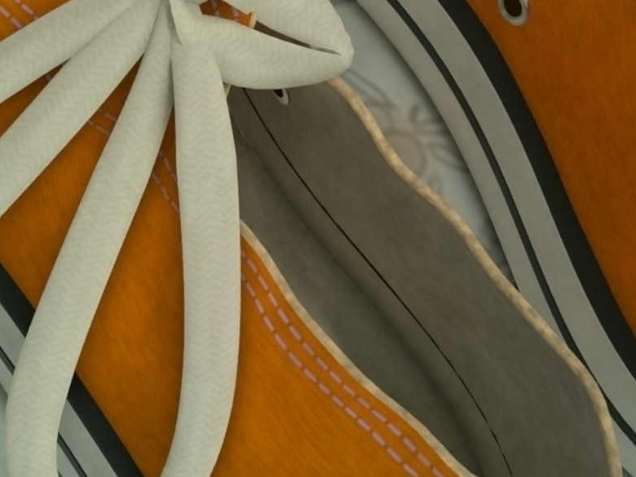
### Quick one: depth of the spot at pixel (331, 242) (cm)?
41.0 cm.

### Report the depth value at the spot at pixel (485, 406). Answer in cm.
39.6 cm.

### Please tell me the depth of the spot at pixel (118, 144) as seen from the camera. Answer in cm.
35.1 cm.

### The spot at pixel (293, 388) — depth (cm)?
34.8 cm.

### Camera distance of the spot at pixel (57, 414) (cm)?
35.2 cm.

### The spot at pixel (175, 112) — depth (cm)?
34.7 cm.

